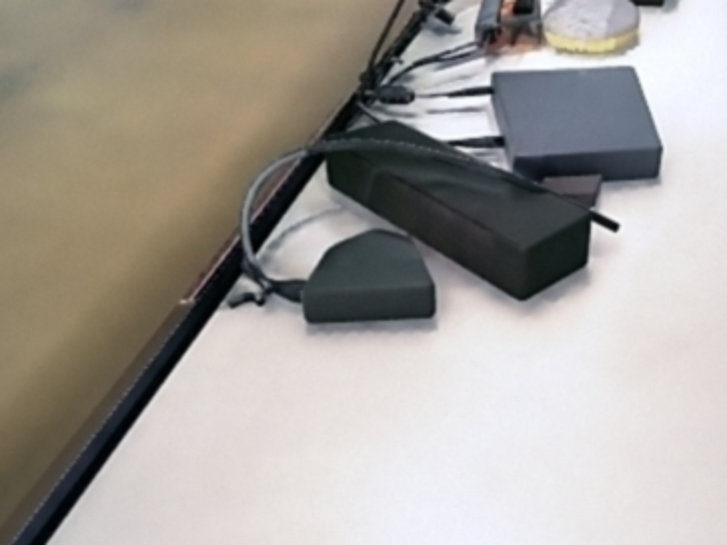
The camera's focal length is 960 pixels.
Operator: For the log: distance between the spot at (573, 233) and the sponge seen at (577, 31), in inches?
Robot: 14.0
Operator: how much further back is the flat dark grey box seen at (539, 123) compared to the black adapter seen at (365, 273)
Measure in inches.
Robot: 5.5
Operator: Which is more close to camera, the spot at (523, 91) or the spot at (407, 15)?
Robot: spot at (523, 91)
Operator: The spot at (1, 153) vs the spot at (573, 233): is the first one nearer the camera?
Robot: No.
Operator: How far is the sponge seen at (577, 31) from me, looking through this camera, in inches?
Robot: 35.8
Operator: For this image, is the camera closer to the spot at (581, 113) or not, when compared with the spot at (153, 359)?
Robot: No.
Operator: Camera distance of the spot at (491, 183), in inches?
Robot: 26.2
